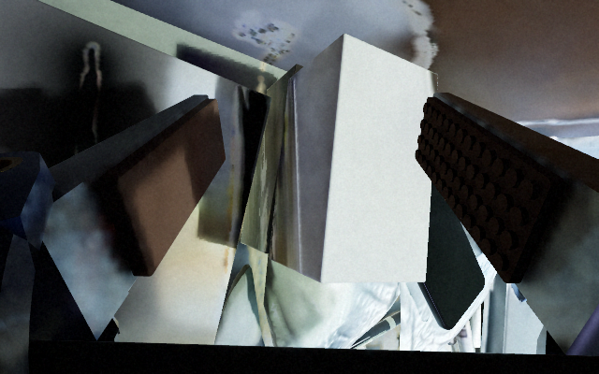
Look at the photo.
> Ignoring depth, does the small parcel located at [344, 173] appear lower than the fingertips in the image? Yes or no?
yes
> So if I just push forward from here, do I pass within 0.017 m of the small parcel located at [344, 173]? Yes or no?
no
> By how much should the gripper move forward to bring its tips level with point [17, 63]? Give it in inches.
2.3 in
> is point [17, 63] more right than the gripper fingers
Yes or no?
no
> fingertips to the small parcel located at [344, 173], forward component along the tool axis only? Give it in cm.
3.2 cm
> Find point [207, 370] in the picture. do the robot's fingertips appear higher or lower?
higher
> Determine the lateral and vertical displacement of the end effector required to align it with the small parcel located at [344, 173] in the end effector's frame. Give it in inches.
0.5 in to the right / 1.3 in down
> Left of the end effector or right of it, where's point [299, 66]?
left
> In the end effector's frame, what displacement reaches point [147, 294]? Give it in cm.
9.4 cm to the left / 10.7 cm down / 2.0 cm forward
